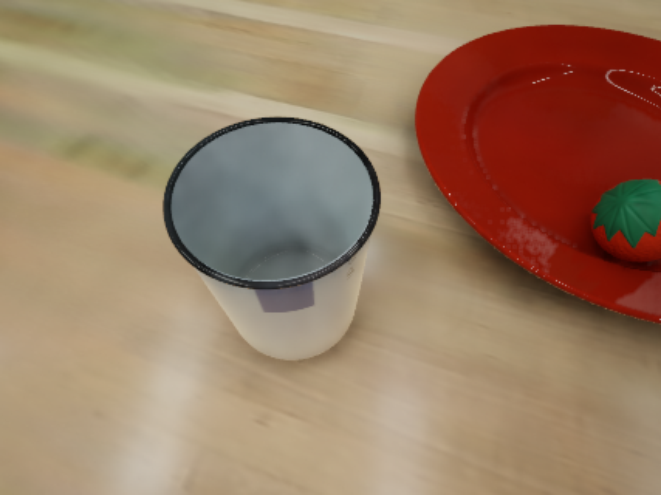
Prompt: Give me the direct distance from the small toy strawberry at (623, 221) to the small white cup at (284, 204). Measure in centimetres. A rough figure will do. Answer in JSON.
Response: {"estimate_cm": 17}

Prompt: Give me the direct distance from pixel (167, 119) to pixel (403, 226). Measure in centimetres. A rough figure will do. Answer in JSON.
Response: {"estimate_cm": 19}

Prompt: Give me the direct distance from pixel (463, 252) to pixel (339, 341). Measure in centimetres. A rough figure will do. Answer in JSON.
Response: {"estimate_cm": 9}

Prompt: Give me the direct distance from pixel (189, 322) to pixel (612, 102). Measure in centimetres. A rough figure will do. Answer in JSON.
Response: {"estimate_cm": 34}

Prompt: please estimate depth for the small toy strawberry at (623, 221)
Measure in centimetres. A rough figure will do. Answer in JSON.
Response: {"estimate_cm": 20}

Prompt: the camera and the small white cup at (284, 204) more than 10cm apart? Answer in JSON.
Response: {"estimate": true}

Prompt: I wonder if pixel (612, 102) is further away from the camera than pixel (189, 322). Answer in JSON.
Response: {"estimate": true}

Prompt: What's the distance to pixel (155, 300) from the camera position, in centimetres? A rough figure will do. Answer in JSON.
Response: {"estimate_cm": 21}

